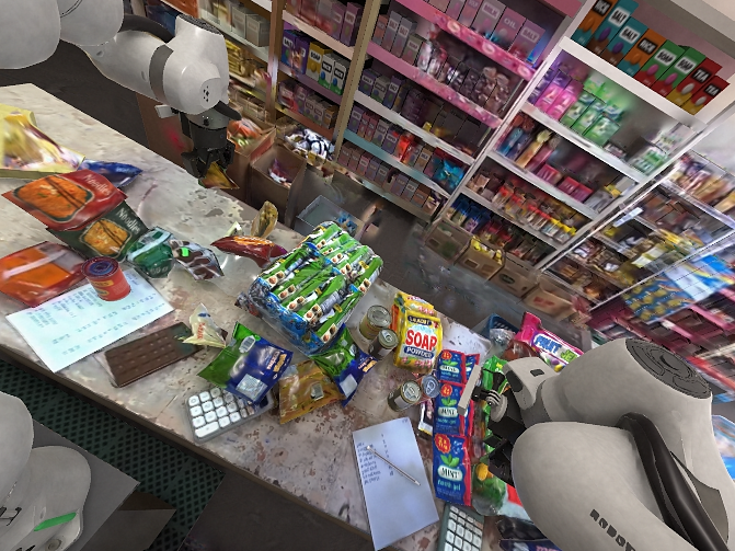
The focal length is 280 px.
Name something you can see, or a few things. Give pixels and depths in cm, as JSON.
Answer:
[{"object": "red noodle packet", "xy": [80, 190], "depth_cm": 63.6}, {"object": "yellow detergent bag", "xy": [416, 345], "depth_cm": 71.2}, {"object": "gold packet", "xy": [301, 381], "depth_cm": 60.6}]

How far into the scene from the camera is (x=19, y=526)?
346 millimetres

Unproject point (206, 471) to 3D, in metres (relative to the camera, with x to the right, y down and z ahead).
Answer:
(-0.673, 0.847, 1.228)

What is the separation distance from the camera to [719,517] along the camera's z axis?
0.623 feet

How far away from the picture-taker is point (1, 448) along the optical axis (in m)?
0.209

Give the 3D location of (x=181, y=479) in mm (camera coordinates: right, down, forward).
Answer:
(-754, 849, 1192)

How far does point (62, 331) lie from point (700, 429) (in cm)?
93.1

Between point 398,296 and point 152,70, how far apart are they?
2.311ft

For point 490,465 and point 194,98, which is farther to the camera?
point 194,98

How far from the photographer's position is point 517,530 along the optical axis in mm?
554

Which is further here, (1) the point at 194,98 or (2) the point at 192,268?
(2) the point at 192,268

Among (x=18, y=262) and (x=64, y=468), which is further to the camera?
(x=18, y=262)

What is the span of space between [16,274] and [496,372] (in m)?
0.915

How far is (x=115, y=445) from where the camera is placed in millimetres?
1200

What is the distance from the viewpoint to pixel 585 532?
181 mm

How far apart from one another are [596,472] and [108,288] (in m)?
0.808

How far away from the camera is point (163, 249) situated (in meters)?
0.716

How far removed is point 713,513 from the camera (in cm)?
19.1
